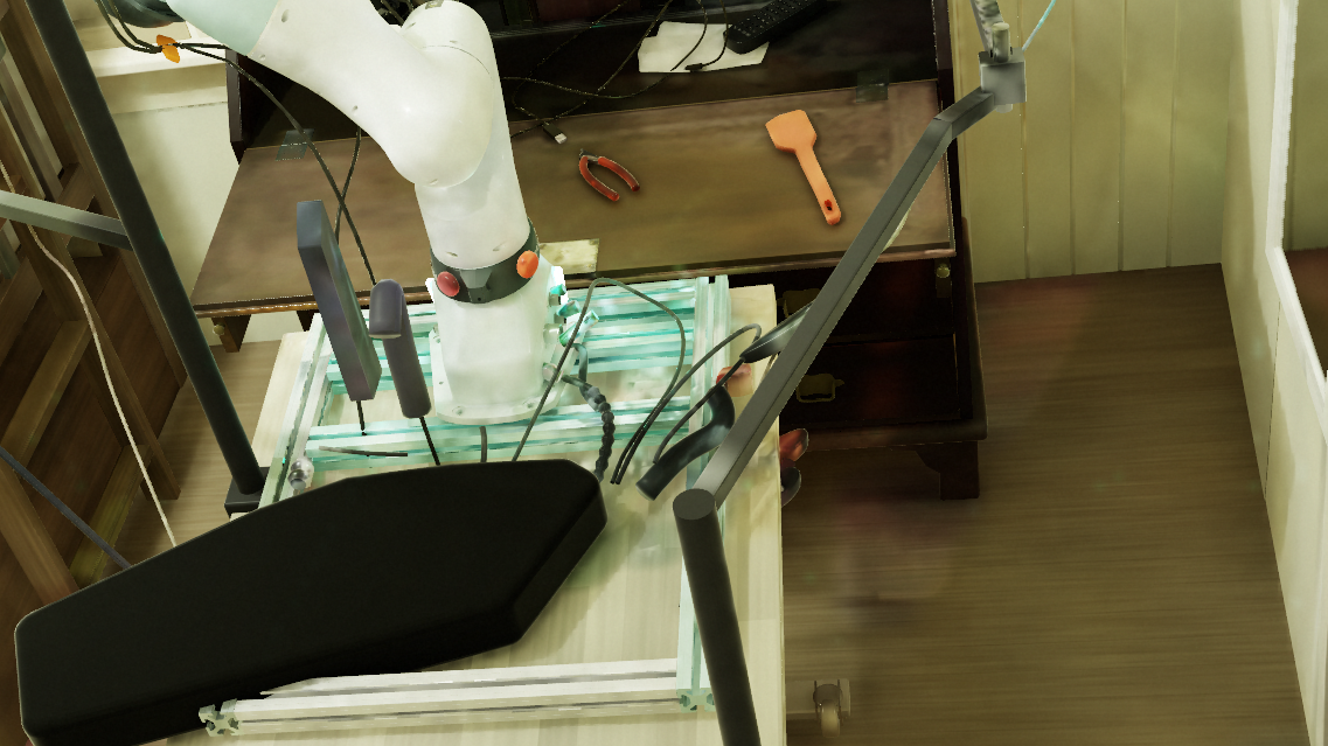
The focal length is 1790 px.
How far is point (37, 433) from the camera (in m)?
2.76
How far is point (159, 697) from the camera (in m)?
1.74
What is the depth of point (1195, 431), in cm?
289.2
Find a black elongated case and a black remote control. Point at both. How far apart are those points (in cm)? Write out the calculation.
Black elongated case: pixel (451, 559), depth: about 179.4 cm
Black remote control: pixel (765, 26), depth: about 247.8 cm
Offset across the image: about 76.8 cm
Depth offset = 247.8 - 179.4 = 68.4 cm
Straight-line distance = sqrt(offset across the image^2 + depth offset^2) = sqrt(76.8^2 + 68.4^2) = 102.8 cm
